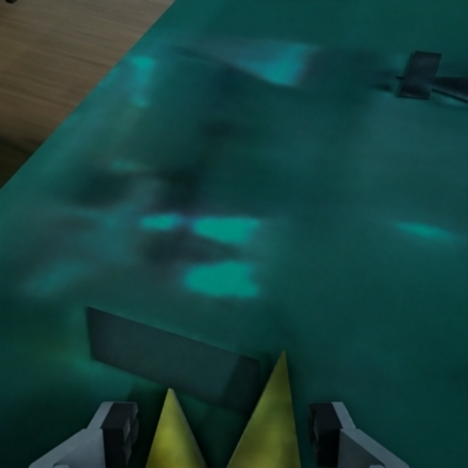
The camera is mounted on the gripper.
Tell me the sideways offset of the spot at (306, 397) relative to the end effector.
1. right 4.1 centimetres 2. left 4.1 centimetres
1
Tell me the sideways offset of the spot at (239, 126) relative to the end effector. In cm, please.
right 0.9 centimetres
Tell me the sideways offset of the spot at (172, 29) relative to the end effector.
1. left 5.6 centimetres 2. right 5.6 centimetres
1
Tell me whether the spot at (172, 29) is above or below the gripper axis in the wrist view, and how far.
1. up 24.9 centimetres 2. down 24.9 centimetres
1
